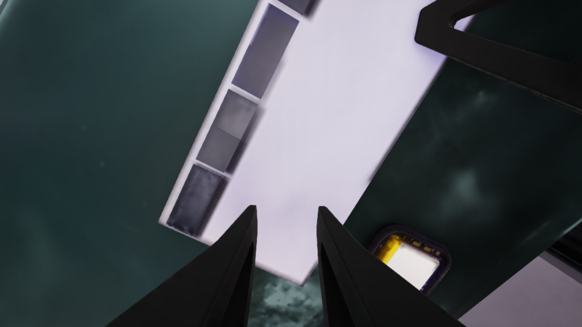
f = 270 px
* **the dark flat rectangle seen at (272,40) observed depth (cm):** 12.9
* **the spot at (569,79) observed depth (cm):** 8.3
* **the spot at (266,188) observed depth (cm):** 14.8
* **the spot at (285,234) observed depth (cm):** 15.6
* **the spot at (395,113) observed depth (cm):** 14.0
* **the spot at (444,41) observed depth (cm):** 11.7
